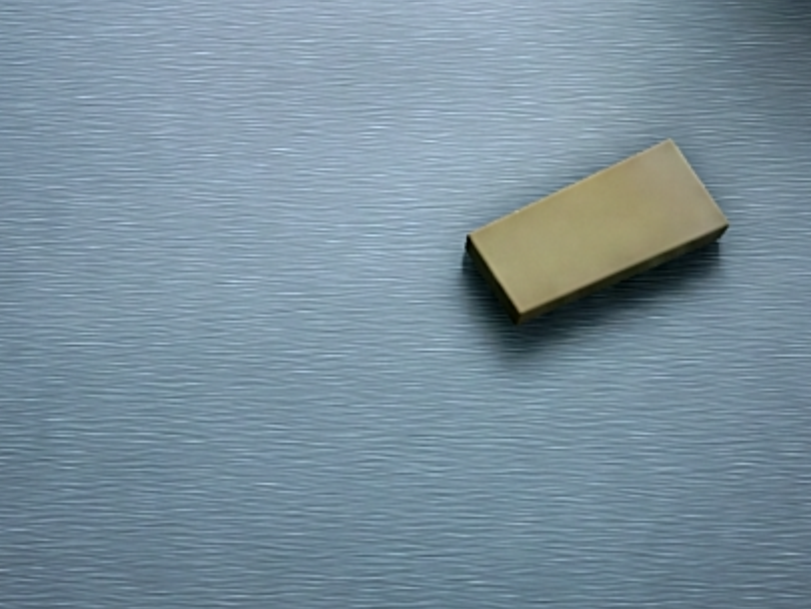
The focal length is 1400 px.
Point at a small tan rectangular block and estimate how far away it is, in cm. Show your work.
Location: (549, 267)
Edges: (488, 285), (702, 185)
Size in the image = √((702 − 488)² + (285 − 185)²) = 236 px
Real size ≈ 6.9 cm
Depth = focal length × real size ÷ size in the image = 1400 × 6.9 ÷ 236 = 40.9 cm
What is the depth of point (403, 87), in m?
0.429
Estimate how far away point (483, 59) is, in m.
0.433
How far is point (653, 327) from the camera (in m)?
0.397
